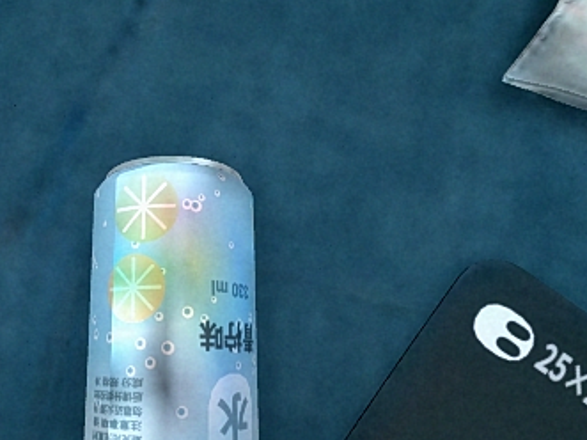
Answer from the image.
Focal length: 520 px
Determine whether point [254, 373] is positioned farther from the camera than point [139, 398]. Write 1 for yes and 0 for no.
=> 1
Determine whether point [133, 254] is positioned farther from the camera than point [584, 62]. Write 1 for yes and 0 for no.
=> 0
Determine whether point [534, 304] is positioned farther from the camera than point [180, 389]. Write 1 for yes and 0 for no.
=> 1
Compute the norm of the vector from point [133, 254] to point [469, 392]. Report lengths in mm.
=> approx. 137 mm
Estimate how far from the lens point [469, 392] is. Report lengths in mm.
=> approx. 207 mm
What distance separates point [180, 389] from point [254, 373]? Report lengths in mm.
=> approx. 29 mm
